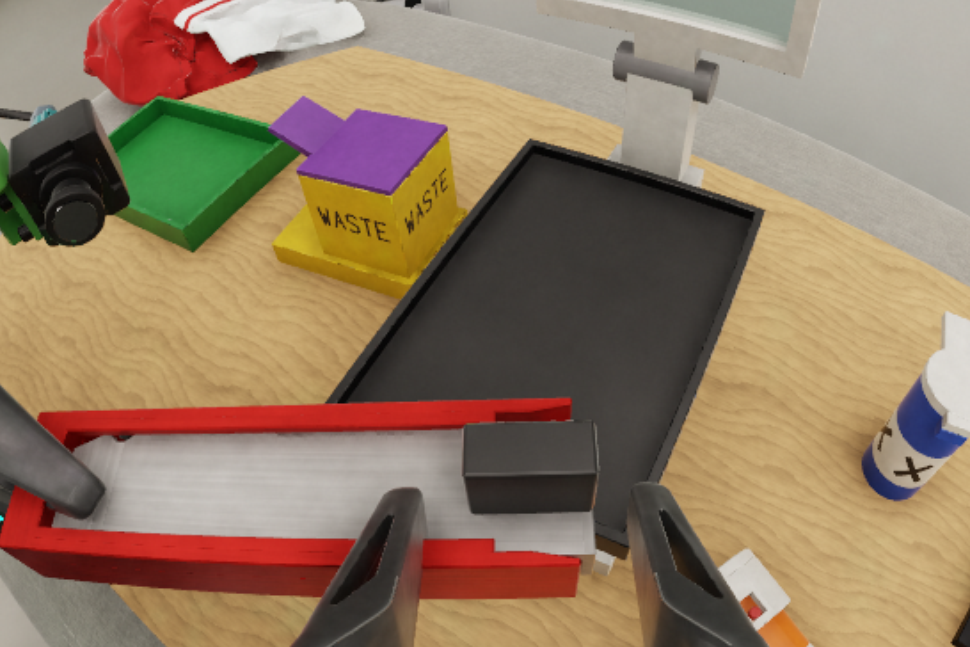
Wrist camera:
(1) Does the blue pot seen at (894, 454) lie left or right of the jaws? Format: JSON
Solution: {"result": "right"}
(2) Does the surface at (452, 114) lie left or right of the jaws? Format: JSON
Solution: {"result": "left"}
(3) Does the waste bin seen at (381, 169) lie left or right of the jaws? Format: JSON
Solution: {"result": "left"}
(4) Does the surface at (25, 589) lie left or right of the jaws? Format: JSON
Solution: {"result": "left"}
(5) Does the TCP fall short of the waste bin after 0.09 m along its heading? Format: JSON
Solution: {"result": true}
